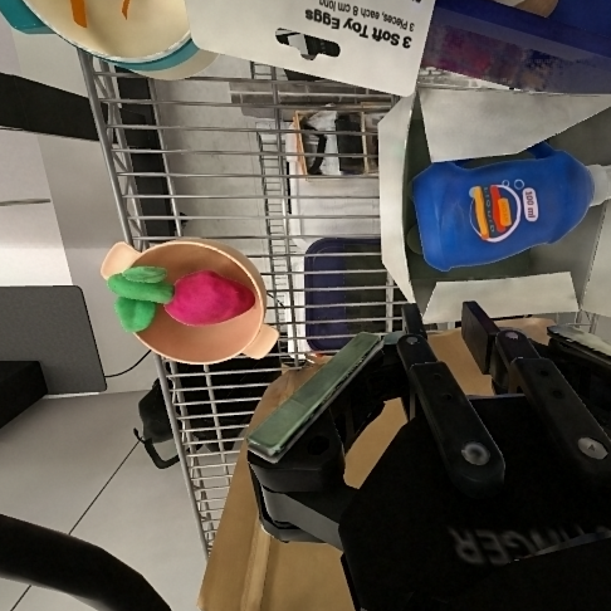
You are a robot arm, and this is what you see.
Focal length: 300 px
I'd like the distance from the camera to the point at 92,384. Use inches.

54.5 in

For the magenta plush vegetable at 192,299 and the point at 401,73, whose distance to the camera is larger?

the magenta plush vegetable at 192,299

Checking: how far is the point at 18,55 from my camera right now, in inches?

37.8 in

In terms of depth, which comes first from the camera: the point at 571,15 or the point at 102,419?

the point at 571,15

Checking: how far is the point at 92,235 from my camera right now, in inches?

45.2 in

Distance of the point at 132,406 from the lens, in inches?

51.3 in

